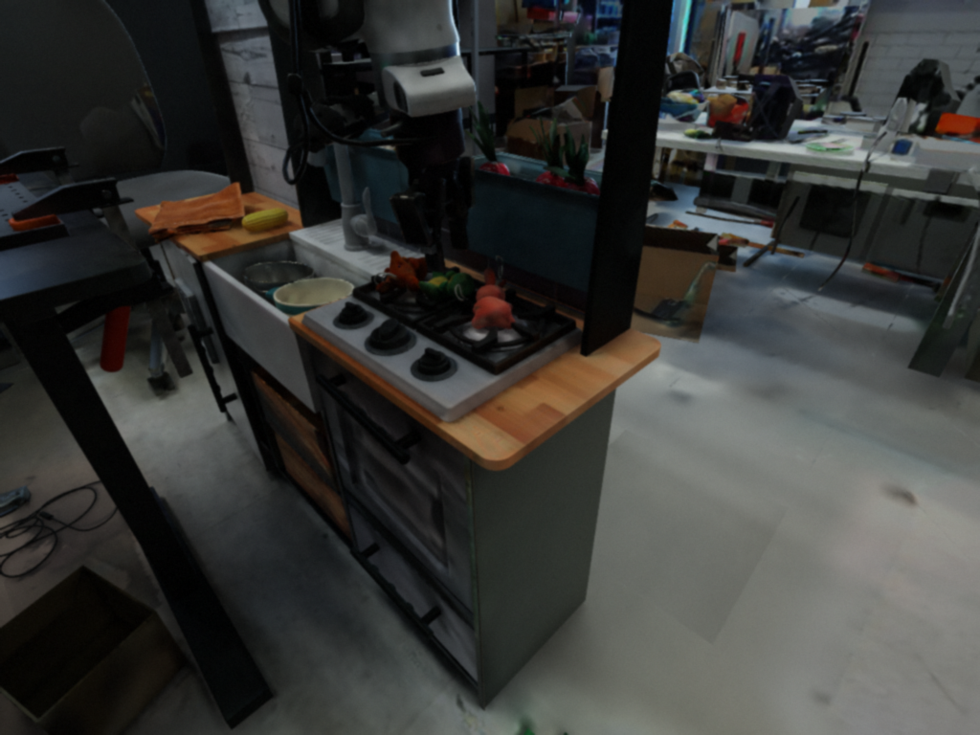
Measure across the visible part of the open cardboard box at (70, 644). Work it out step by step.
True size ≈ 23.8 cm
Endpoints: (29, 605), (140, 711)
Size in the image = √((140 − 29)² + (711 − 605)²) = 153 px
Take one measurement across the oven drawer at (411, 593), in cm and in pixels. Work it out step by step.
True size ≈ 6.0 cm
Endpoints: (398, 607), (425, 580)
Size in the image = √((425 − 398)² + (607 − 580)²) = 38 px
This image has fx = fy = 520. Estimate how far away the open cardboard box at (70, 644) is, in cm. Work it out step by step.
Distance = focal length × true size ÷ size in the image = 520 × 23.8 ÷ 153 = 80.9 cm
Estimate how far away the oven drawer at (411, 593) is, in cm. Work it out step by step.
Distance = focal length × true size ÷ size in the image = 520 × 6.0 ÷ 38 = 82.1 cm
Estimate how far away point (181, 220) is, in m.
0.999
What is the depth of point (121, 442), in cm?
75.9
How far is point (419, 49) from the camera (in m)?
0.465
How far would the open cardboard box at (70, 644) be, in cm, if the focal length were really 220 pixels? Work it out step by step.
Distance = focal length × true size ÷ size in the image = 220 × 23.8 ÷ 153 = 34.2 cm
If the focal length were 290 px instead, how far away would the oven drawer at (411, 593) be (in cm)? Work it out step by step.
Distance = focal length × true size ÷ size in the image = 290 × 6.0 ÷ 38 = 45.8 cm
